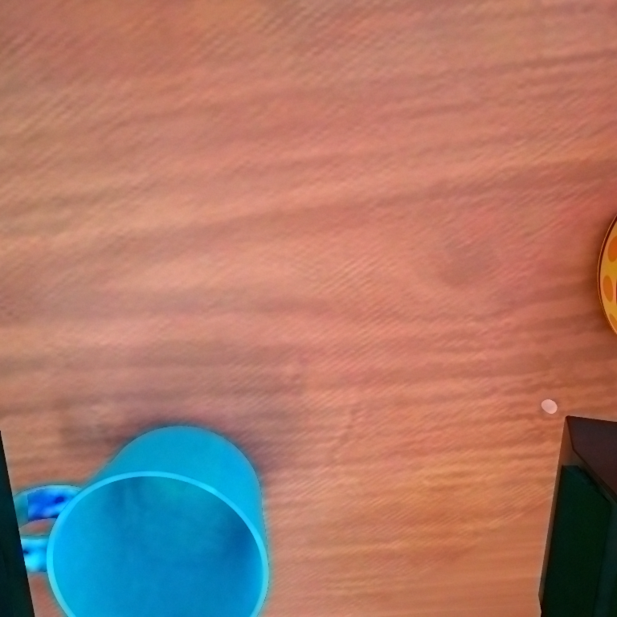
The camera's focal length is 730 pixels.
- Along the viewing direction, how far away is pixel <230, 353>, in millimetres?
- In camera coordinates, pixel <230, 353> has a depth of 210 mm.
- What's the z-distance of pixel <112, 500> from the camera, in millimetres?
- In camera coordinates, pixel <112, 500> has a depth of 215 mm.
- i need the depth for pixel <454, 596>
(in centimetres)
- Looking through the camera, pixel <454, 596> is about 23.1 cm away.
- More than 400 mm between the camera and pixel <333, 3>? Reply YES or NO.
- NO
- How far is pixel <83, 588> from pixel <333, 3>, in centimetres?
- The 3D distance between pixel <83, 588> and pixel <333, 3> comes to 16.4 cm.
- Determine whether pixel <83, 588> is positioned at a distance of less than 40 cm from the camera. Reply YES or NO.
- YES
